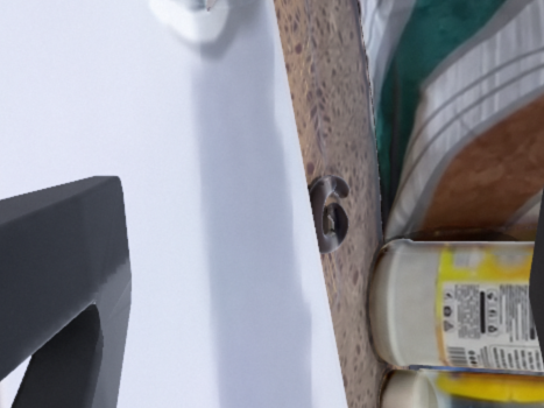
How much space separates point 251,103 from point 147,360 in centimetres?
13.4

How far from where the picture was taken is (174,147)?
0.262m

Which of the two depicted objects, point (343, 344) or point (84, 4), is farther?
point (343, 344)

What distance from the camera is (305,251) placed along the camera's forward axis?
34.6 cm

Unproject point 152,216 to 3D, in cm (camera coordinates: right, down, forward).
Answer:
(-3.3, 0.3, 24.1)

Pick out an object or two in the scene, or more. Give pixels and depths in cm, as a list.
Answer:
- dark curled band [332,237]: 48.4 cm

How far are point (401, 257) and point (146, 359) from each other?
36.8 centimetres

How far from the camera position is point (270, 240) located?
12.40 inches

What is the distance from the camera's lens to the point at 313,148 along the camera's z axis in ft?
1.585

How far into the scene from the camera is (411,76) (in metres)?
0.585

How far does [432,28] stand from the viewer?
1.865 ft

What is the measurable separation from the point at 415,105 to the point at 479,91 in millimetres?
44

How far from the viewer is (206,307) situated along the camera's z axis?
0.258 m

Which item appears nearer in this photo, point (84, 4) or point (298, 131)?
point (84, 4)

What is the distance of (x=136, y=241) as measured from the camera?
230mm

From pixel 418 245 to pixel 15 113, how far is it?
0.417m

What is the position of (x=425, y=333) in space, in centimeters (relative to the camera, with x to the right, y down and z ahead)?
(9.8, 8.3, 55.1)

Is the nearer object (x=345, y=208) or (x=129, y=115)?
(x=129, y=115)
